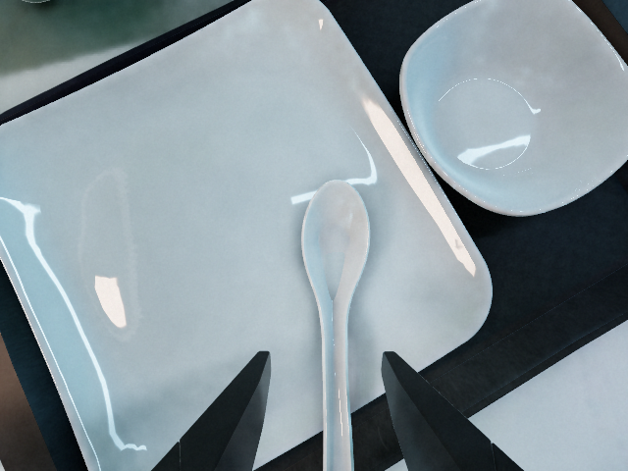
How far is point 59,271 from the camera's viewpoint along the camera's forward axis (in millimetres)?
133

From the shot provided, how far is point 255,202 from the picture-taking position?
14.0 centimetres

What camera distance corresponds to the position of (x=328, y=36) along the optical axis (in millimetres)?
133

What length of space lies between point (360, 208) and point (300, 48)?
111 millimetres

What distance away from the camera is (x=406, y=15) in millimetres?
161

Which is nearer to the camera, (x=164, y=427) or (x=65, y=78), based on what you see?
(x=164, y=427)

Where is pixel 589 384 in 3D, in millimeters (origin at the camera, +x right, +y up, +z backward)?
(179, -97, -143)

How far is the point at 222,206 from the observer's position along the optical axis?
140 millimetres

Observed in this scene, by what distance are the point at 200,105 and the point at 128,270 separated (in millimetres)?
116

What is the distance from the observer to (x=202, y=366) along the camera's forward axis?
13.2 cm

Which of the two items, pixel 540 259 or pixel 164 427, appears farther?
pixel 540 259

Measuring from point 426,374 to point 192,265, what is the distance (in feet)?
0.533

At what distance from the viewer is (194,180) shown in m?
0.141

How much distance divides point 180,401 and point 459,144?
239 mm

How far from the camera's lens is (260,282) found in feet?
0.445

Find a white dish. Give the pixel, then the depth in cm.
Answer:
(514, 70), 14.9 cm

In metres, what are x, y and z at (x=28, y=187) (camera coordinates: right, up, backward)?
(-0.172, 0.029, -0.132)

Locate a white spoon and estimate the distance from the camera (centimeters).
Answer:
(347, 218), 13.2 centimeters

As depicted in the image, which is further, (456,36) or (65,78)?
(65,78)
